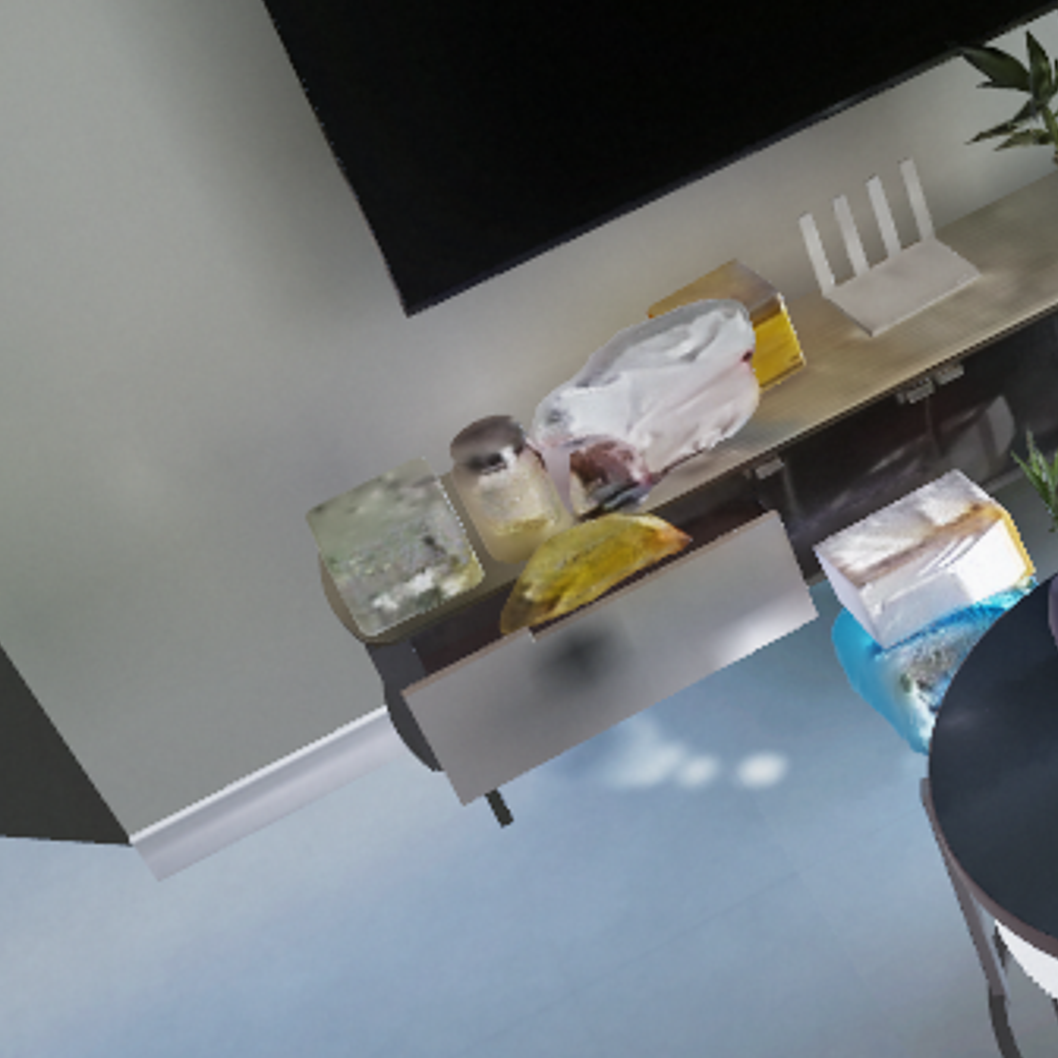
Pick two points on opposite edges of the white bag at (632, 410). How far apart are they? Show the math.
Actual size: about 34.7 cm
Opposite edges: (548, 467), (752, 331)
Size in the image = sqrt((752 - 548)^2 + (467 - 331)^2) = 245 px
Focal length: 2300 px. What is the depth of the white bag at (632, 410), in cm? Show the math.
Distance from the camera = focal length * actual size / size in the image = 2300 * 34.7 / 245 = 325.8 cm
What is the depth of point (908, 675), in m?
3.302
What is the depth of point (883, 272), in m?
3.569
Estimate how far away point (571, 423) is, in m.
3.231
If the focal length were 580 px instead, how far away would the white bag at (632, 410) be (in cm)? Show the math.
Distance from the camera = focal length * actual size / size in the image = 580 * 34.7 / 245 = 82.1 cm
